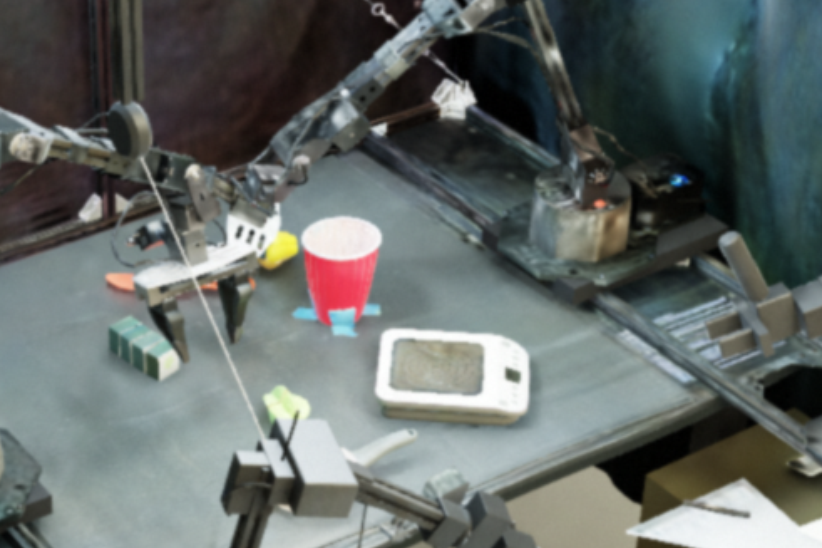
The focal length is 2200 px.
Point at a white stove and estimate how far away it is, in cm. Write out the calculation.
Pixel: (464, 367)
Opposite edges: (376, 372), (528, 382)
Size in the image = sqrt((528 - 376)^2 + (382 - 372)^2) = 152 px
Real size: about 18.4 cm
Distance from the camera = focal length * real size / size in the image = 2200 * 18.4 / 152 = 266.3 cm
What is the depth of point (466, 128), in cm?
322.8
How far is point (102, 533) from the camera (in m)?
2.475
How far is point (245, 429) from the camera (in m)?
2.631
